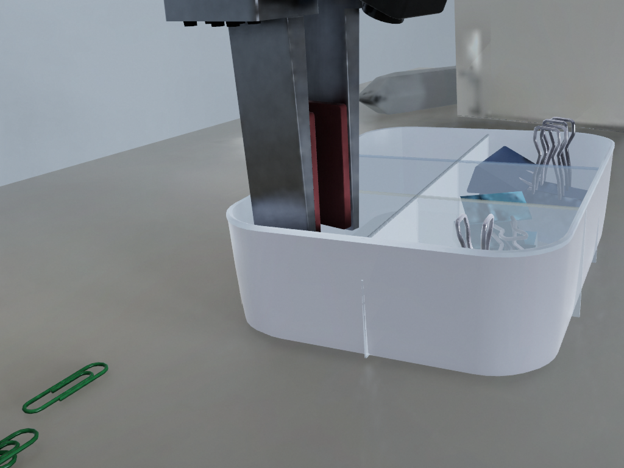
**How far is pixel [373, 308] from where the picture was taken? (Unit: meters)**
~0.217 m

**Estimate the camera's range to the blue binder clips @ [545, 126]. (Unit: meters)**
~0.284 m

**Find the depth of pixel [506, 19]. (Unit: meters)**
~0.519 m

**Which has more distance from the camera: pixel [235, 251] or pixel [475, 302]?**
pixel [235, 251]

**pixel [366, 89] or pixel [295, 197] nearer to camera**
pixel [295, 197]

